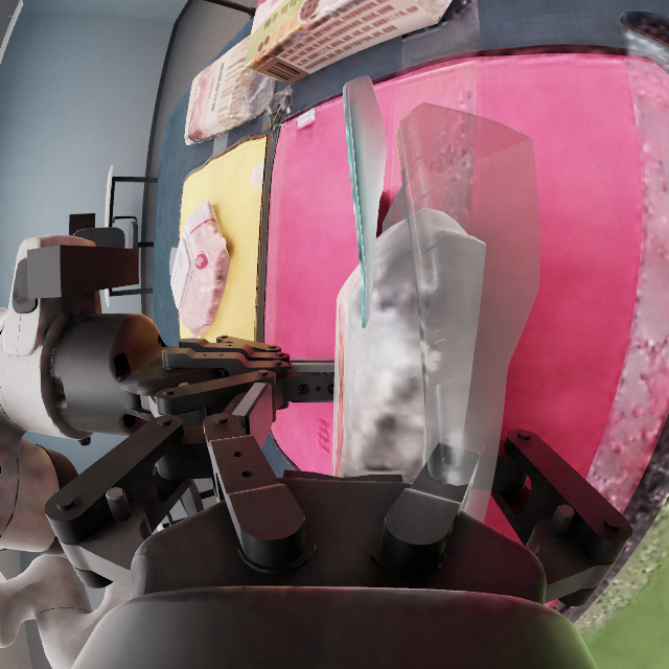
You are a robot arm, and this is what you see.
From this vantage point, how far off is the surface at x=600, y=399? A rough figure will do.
Somewhere near 10 cm.
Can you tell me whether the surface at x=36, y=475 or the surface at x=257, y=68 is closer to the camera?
The closer one is the surface at x=36, y=475.
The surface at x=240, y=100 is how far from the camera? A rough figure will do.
The camera is 27 cm from the surface at x=240, y=100.
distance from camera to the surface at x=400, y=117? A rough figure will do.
Maybe 16 cm.
